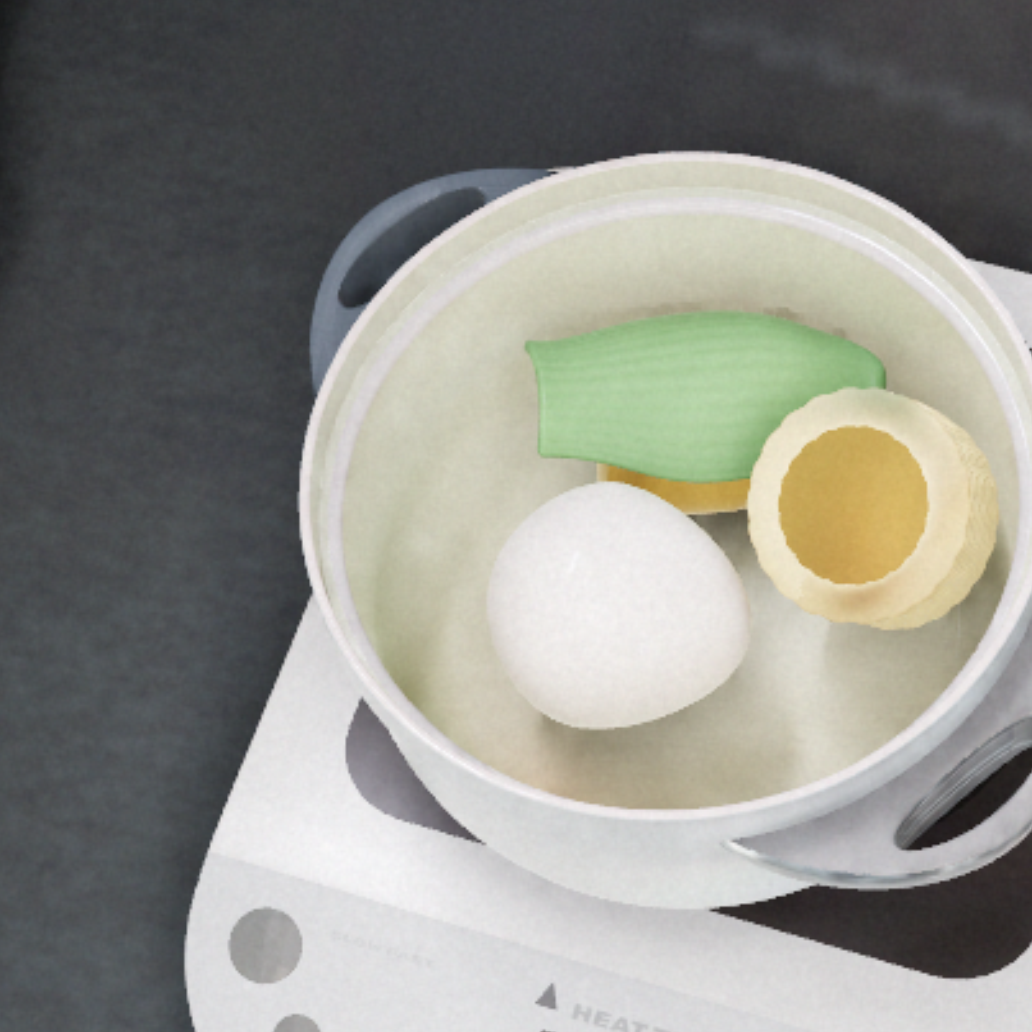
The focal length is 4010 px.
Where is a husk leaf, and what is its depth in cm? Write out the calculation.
Location: (685, 395)
Endpoints: (540, 415), (885, 377)
Size in the image = √((885 − 540)² + (415 − 377)²) = 347 px
Actual size ≈ 5.8 cm
Depth = focal length × actual size / size in the image = 4010 × 5.8 / 347 = 67.0 cm
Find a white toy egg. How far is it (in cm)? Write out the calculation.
Location: (597, 620)
Endpoints: (522, 522), (698, 698)
Size in the image = √((698 − 522)² + (698 − 522)²) = 249 px
Actual size ≈ 4.0 cm
Depth = focal length × actual size / size in the image = 4010 × 4.0 / 249 = 64.4 cm
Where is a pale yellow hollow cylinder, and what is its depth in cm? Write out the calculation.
Location: (879, 480)
Endpoints: (750, 489), (995, 525)
Size in the image = √((995 − 750)² + (525 − 489)²) = 248 px
Actual size ≈ 3.9 cm
Depth = focal length × actual size / size in the image = 4010 × 3.9 / 248 = 63.1 cm
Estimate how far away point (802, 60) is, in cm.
75.8
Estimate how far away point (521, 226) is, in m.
0.654
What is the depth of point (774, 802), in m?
0.595
